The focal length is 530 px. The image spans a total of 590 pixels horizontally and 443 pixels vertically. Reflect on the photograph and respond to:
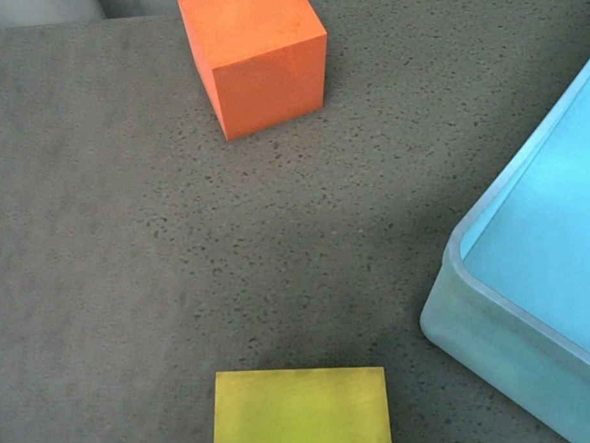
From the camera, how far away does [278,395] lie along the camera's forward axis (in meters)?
0.18

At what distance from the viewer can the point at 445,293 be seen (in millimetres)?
181

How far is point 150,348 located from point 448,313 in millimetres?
138

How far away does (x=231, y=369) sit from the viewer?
24.4 cm

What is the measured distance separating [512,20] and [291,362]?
0.25m

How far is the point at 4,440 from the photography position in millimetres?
232

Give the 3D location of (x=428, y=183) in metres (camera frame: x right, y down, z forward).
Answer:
(0.071, -0.020, 0.282)

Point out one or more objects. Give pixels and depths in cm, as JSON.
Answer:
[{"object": "orange block", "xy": [277, 79], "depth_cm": 26.3}]

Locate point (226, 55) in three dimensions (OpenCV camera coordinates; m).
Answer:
(-0.031, -0.077, 0.242)

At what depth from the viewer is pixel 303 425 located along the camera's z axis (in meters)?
0.17

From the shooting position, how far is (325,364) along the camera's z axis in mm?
244

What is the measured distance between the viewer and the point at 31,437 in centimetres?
23.2

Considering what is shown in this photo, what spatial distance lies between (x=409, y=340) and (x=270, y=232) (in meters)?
0.09

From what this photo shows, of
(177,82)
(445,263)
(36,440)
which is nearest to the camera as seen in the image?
(445,263)

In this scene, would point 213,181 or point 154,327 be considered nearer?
point 154,327

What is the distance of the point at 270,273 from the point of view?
262mm

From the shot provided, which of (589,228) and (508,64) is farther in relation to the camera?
(508,64)
